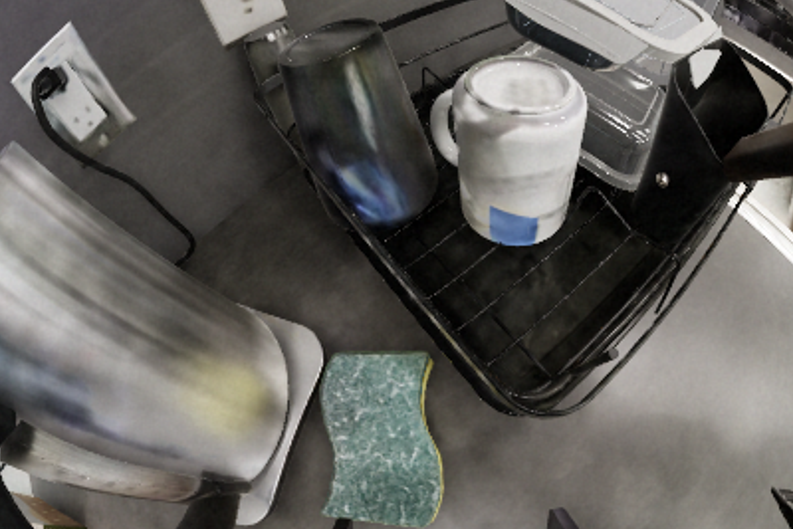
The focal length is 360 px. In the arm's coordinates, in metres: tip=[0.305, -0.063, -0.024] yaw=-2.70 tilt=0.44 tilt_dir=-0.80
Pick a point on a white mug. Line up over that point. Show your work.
White mug: at (514, 155)
Going straight down, the gripper lands at: (458, 503)
Gap right in the image ≈ 0.040 m
Gap up in the image ≈ 0.160 m
Image right, in the arm's axes = (cos(yaw), sin(yaw)) = (cos(-2.70), sin(-2.70)) = (-0.904, -0.427)
Image up, in the arm's axes = (-sin(yaw), cos(yaw)) = (0.427, -0.904)
Move = gap right * image right + gap up * image up = 0.040 * (-0.904, -0.427) + 0.160 * (0.427, -0.904) = (0.032, -0.162) m
Target = tip + move = (0.305, -0.063) + (0.032, -0.162) = (0.337, -0.225) m
Length of the move = sqrt(0.032^2 + (-0.162)^2) = 0.165 m
Lined up before moving (within 0.02 m)? 0.165 >= 0.02, so no
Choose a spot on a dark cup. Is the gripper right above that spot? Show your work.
Dark cup: at (381, 175)
Going straight down, the gripper lands at: (458, 503)
Gap right in the image ≈ -0.033 m
Gap up in the image ≈ 0.187 m
Image right, in the arm's axes = (cos(yaw), sin(yaw)) = (cos(-2.70), sin(-2.70)) = (-0.904, -0.427)
Image up, in the arm's axes = (-sin(yaw), cos(yaw)) = (0.427, -0.904)
Move = gap right * image right + gap up * image up = -0.033 * (-0.904, -0.427) + 0.187 * (0.427, -0.904) = (0.110, -0.155) m
Target = tip + move = (0.305, -0.063) + (0.110, -0.155) = (0.415, -0.218) m
Length of the move = sqrt(0.110^2 + (-0.155)^2) = 0.190 m
Lined up (within 0.02 m)? 0.190 >= 0.02, so no
